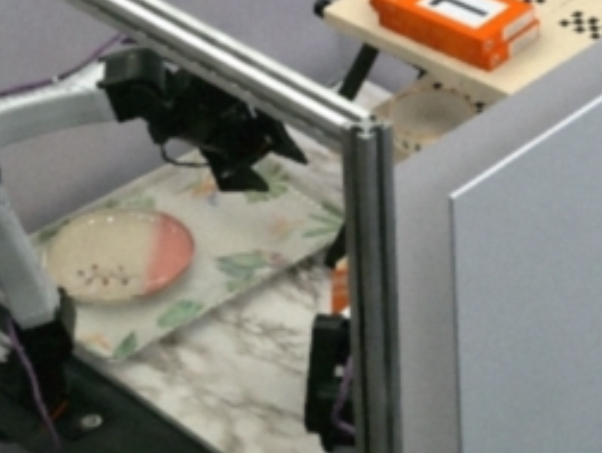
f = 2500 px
farther object (the orange shaving razor box at (483, 17) | pixel (581, 375)): The orange shaving razor box at (483, 17).
the cream plate at (145, 257) depth (from camera): 3.5 m.
viewer distance to pixel (106, 451): 3.2 m.
distance between the cream plate at (145, 257) and the orange shaving razor box at (483, 17): 0.7 m.
pixel (500, 197) or pixel (250, 257) farther away: Pixel (250, 257).
nearer of pixel (27, 293) and pixel (480, 447): Pixel (480, 447).
pixel (70, 408) distance from lens: 3.2 m.
